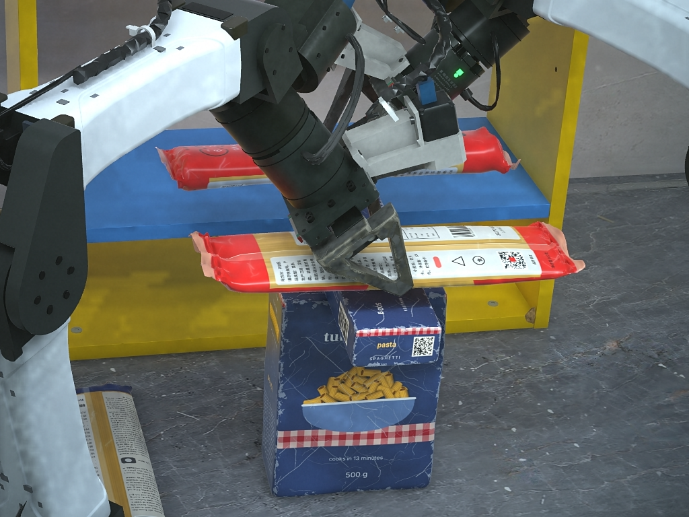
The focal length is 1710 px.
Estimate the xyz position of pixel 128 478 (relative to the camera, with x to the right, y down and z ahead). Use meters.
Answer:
(-0.182, 0.186, 1.447)

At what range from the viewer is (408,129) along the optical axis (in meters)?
1.267

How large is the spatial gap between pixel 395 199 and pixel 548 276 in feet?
1.235

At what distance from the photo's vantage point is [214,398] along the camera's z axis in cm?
161.1

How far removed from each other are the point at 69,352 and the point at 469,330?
0.404m

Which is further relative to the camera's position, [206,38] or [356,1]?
[356,1]

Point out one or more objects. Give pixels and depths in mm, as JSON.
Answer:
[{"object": "pasta bag", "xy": [441, 245], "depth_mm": 1330}]

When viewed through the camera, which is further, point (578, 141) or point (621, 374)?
point (578, 141)

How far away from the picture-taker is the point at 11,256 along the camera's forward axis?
0.997 meters

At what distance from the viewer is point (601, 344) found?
174.2cm

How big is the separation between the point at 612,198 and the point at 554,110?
0.397 m

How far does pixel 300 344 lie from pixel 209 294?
0.356 m

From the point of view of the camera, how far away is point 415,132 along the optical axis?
1.274m

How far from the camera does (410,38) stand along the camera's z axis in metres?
1.938

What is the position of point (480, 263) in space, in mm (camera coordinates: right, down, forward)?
(105, 4, 1314)

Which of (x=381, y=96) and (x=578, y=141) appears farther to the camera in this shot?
(x=578, y=141)

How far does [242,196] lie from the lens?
1662mm

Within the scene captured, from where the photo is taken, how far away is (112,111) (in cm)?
104.8
